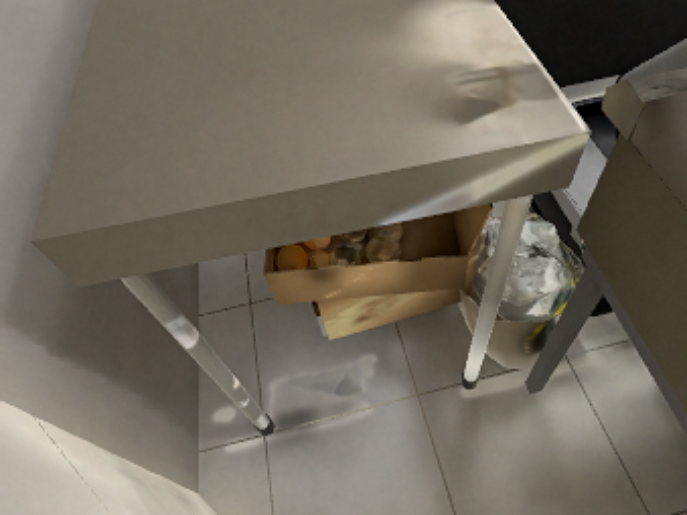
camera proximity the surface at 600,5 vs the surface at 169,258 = The surface at 169,258.
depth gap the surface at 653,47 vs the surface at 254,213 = 140.1 cm.
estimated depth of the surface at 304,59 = 72.9 cm.
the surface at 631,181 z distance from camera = 66.2 cm.
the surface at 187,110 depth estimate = 68.3 cm.
